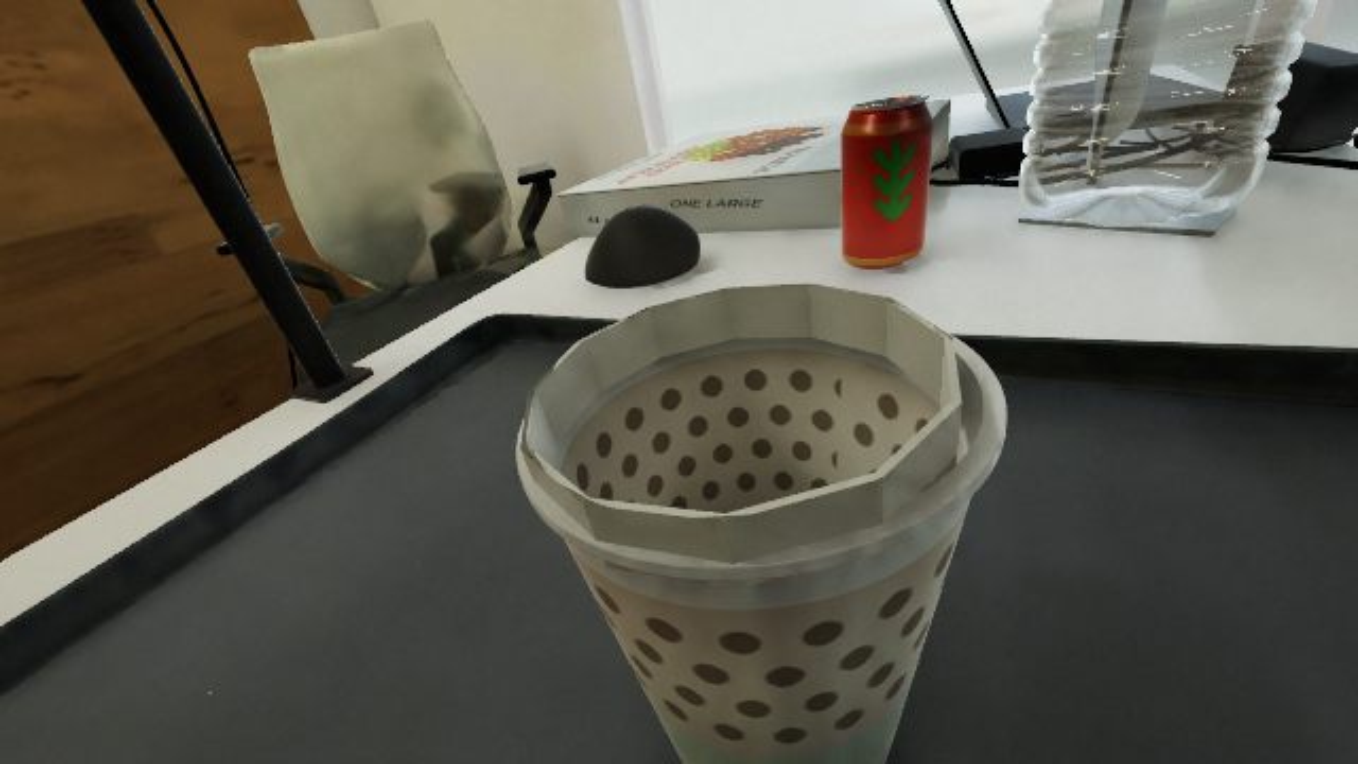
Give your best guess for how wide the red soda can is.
Probably around 6.4 centimetres.
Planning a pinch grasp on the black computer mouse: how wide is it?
About 10.7 centimetres, judging by the image.
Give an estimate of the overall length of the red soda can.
13.2 centimetres.
